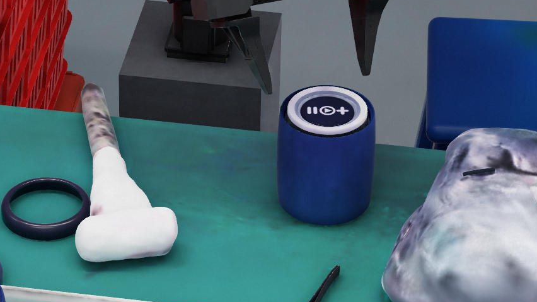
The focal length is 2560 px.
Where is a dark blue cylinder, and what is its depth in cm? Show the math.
Position in the image: (326, 137)
Edges: (322, 225), (328, 85)
Apparent size = √((328 − 322)² + (225 − 85)²) = 140 px
Real size ≈ 12.5 cm
Distance from the camera = focal length × real size ÷ apparent size = 2560 × 12.5 ÷ 140 = 228.6 cm
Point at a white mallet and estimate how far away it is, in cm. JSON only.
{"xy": [122, 210], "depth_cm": 222.9}
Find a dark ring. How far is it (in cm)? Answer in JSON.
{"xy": [9, 219], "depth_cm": 226.3}
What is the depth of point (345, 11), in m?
3.650
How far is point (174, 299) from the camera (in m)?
2.191
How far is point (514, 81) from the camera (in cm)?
293.1
